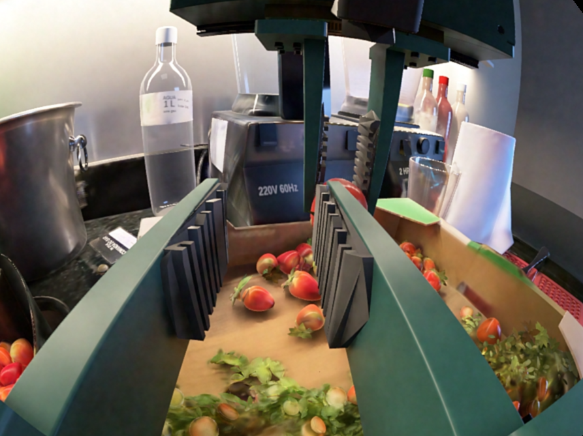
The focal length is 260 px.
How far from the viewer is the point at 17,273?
5.19 inches

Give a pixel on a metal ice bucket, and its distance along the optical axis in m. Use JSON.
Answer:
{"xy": [9, 165], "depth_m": 0.148}

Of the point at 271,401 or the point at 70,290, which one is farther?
the point at 70,290

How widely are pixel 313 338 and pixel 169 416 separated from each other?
12.9cm

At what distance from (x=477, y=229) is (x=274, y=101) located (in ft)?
1.079

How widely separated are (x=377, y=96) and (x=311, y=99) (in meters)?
0.031

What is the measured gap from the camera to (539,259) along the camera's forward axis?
30.3 cm

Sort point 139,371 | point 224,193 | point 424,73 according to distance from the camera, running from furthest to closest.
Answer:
point 424,73 > point 224,193 > point 139,371

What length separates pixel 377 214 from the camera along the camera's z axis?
322 millimetres

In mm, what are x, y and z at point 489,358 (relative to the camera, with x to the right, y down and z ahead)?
(166, 114, 144)

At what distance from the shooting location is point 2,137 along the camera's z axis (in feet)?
0.428

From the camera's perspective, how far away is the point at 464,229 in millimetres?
301

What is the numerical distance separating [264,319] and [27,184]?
1.004ft

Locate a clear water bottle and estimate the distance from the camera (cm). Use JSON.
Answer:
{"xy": [160, 109], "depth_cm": 30.1}

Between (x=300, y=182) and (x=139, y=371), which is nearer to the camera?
(x=139, y=371)

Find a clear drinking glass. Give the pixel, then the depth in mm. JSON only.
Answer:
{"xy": [435, 184], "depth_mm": 294}

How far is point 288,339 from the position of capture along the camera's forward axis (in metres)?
0.195

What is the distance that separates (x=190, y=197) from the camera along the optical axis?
60 millimetres

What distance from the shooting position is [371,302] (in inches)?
1.49

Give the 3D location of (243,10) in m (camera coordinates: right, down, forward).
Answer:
(-0.019, -0.088, 0.082)
